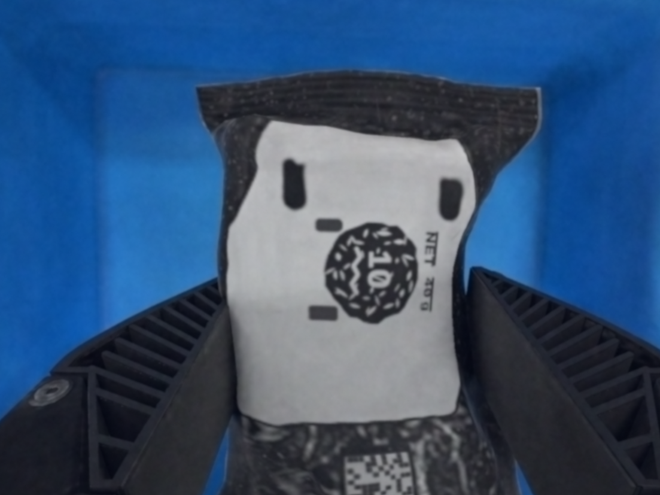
the spot at (331, 433) depth estimate (inches)	3.2
distance camera to the spot at (538, 170) (inches)	8.6
closer: the spot at (70, 484) or the spot at (611, 236)	spot at (70, 484)
camera depth of the spot at (183, 418) (inches)	2.4
the spot at (32, 161) z distance from camera (inches)	6.8
real distance the spot at (32, 161) to the spot at (538, 170) (inches)	10.7
sensor-to-spot at (255, 35) distance (inches)	7.0
